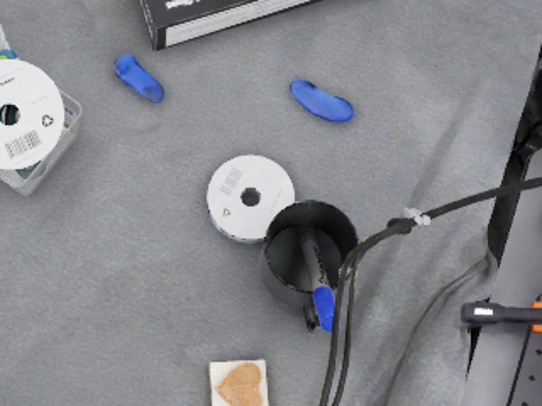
Straight-line distance, the ribbon spool at (44, 100) to the spot at (258, 212), in inches?
=> About 8.9 in.
What's the depth of the ribbon spool at (44, 100) in this frame, in inches?
=> About 41.5 in.
Tell me how far into the scene the spot at (124, 76) sits, measured from the camera. Use inches.
=> About 45.5 in.
Checking: how far is the spot at (351, 134) from my camera right now, in inches?
=> About 46.0 in.
Checking: how far is the spot at (324, 193) from my camera right now, in inches?
=> About 45.2 in.
depth from camera for the spot at (348, 44)
Use inches.
=> About 47.0 in.
quick q: the spot at (107, 63) under 100 in from the cam? (Y/N)
=> Y.
